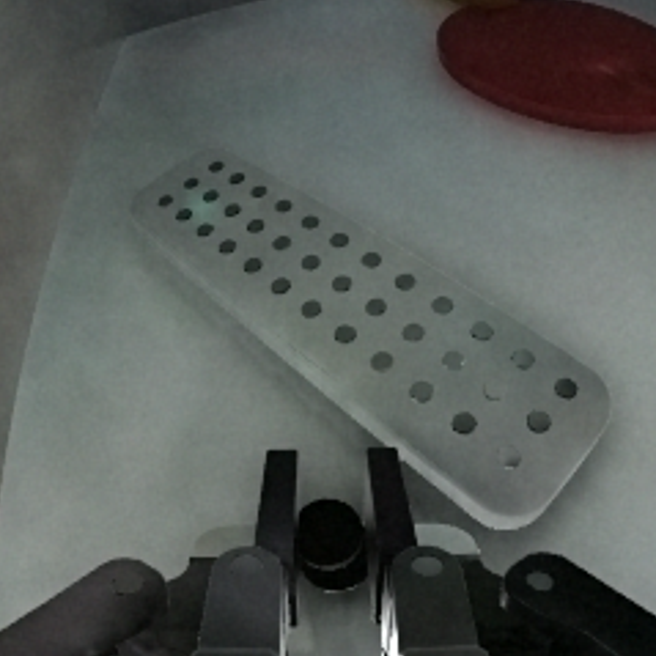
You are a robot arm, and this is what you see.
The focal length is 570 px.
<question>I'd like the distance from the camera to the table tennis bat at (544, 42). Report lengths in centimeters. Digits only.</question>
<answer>26.7</answer>
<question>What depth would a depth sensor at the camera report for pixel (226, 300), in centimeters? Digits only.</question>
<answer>18.0</answer>
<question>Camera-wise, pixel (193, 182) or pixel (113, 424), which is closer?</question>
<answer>pixel (113, 424)</answer>
